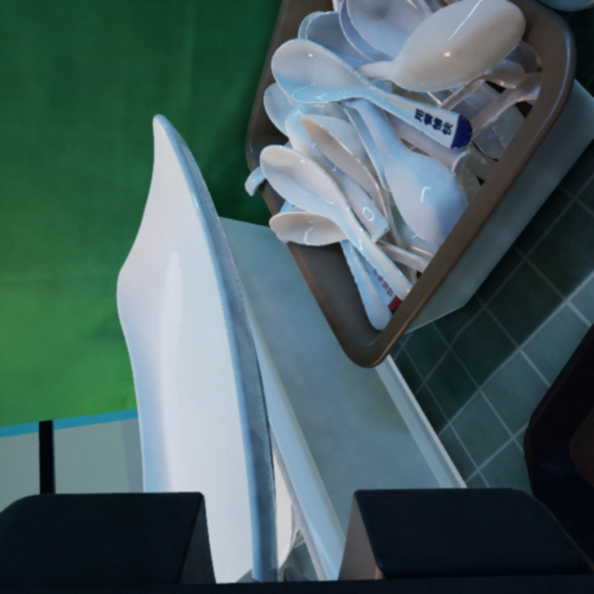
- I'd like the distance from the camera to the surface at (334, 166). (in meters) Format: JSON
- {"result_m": 0.356}
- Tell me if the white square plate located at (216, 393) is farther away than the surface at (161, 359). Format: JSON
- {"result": false}
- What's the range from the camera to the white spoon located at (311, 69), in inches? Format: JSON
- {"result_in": 13.6}
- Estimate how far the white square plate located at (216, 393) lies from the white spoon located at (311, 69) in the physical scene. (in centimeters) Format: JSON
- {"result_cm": 25.2}
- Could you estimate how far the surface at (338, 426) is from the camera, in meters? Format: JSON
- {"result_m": 0.364}
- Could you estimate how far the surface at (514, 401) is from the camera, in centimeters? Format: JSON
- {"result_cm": 32.9}
